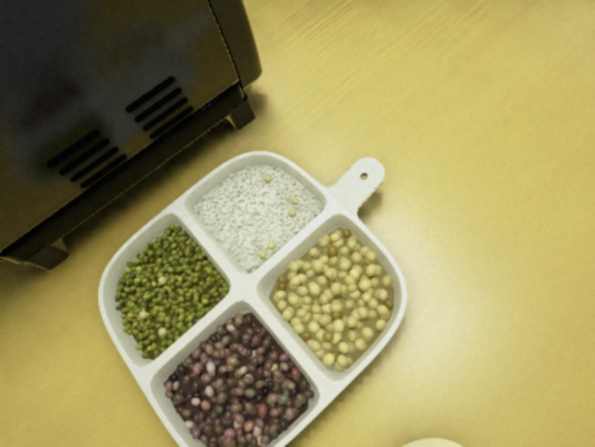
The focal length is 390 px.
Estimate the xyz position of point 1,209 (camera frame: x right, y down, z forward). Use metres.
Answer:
(-0.170, -0.008, 0.230)

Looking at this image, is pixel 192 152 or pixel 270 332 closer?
pixel 270 332

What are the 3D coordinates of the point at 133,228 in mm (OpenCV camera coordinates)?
(-121, 4, 293)

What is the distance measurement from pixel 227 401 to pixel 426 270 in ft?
0.468

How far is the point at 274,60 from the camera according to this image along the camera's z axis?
1.089 feet

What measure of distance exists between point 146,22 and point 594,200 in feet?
0.928

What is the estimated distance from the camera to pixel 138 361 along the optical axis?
0.239m

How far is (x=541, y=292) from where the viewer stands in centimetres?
22.8

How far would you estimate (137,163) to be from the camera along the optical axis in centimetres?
27.1

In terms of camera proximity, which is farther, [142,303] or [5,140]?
[142,303]

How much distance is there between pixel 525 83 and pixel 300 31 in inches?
7.27

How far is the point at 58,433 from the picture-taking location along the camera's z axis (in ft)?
0.806

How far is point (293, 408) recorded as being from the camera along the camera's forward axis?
0.216 meters

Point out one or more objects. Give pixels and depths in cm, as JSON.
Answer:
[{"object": "white divided tray", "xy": [329, 384], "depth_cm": 21.1}]

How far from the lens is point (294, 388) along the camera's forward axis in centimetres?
21.7

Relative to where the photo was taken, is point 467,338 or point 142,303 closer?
point 467,338

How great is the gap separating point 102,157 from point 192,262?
8.6cm

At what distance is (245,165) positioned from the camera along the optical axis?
28.3cm
